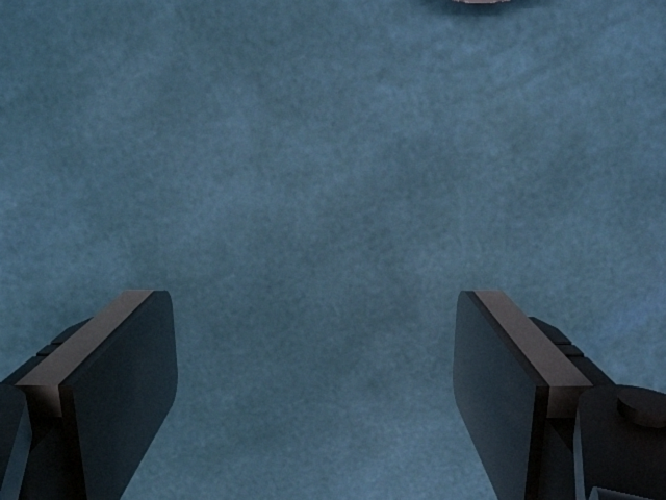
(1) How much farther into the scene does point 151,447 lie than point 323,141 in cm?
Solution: 2.3
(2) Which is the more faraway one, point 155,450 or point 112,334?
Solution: point 155,450
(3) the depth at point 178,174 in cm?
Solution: 14.8
